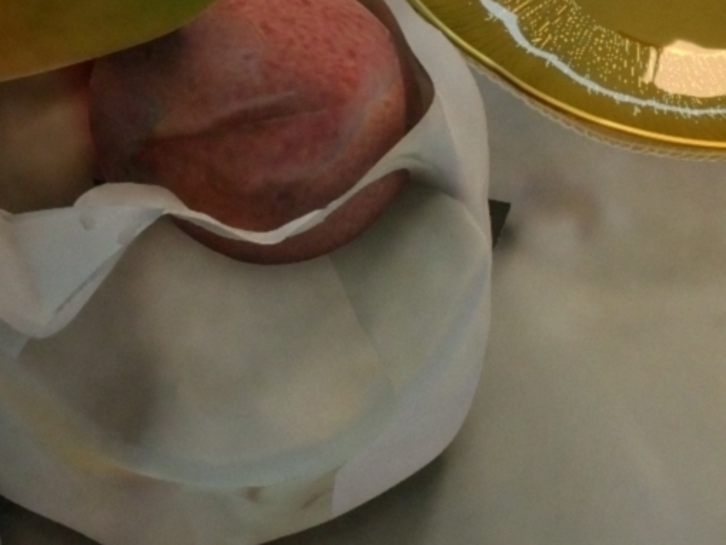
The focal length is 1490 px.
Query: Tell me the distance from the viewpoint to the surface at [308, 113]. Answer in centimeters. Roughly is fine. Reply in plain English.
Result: That's 32 cm.
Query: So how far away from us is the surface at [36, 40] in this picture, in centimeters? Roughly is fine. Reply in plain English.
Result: It's roughly 32 cm from the lens.
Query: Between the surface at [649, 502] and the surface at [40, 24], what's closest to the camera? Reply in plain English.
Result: It looks like the surface at [40, 24] is nearer.
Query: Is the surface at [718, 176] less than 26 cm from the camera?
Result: No.
